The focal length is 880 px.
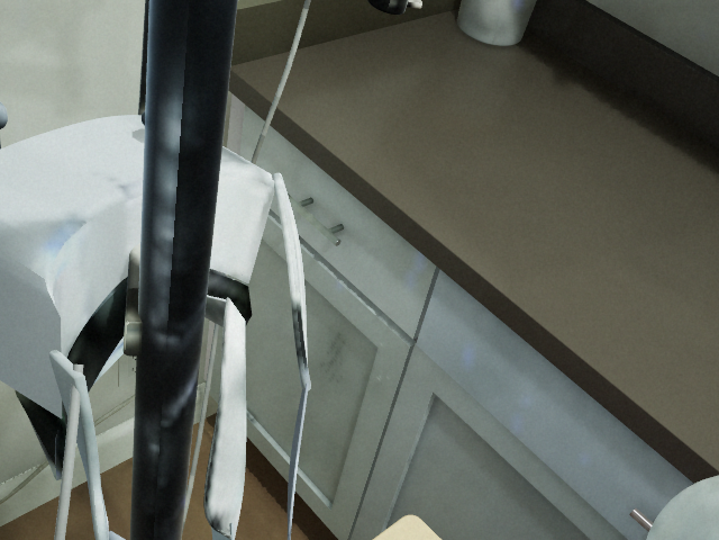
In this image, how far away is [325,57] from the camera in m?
1.495

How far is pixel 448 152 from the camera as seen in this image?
4.423 ft

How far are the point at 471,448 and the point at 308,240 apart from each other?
421 millimetres

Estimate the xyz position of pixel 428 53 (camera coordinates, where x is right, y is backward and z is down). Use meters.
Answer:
(0.124, -1.576, -0.387)

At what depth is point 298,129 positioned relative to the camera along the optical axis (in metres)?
1.332

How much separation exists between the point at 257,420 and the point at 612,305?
90.2cm

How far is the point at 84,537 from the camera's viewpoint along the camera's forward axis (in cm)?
175.9

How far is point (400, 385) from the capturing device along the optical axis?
4.597 ft

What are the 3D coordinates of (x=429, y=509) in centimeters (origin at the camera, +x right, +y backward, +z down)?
(11.7, -146.3, 39.6)

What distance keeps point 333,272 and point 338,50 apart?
1.300ft

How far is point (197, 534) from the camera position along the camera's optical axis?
5.928 feet

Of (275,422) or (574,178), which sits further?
(275,422)

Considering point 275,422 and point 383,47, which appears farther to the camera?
point 275,422

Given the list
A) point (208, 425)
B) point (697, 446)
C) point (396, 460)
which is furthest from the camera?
point (208, 425)

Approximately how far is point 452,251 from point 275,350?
595mm

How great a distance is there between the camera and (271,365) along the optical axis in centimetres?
169.8

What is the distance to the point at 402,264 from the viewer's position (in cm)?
128.1

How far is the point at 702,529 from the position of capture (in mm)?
470

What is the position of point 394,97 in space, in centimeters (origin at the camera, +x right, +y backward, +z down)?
(5.8, -144.1, -28.2)

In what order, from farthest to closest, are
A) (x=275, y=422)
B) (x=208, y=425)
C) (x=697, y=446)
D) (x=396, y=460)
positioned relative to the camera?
(x=208, y=425) → (x=275, y=422) → (x=396, y=460) → (x=697, y=446)

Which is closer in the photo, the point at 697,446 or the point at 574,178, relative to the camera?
the point at 697,446

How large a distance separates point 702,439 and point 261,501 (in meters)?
1.116

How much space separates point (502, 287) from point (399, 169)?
0.262 m
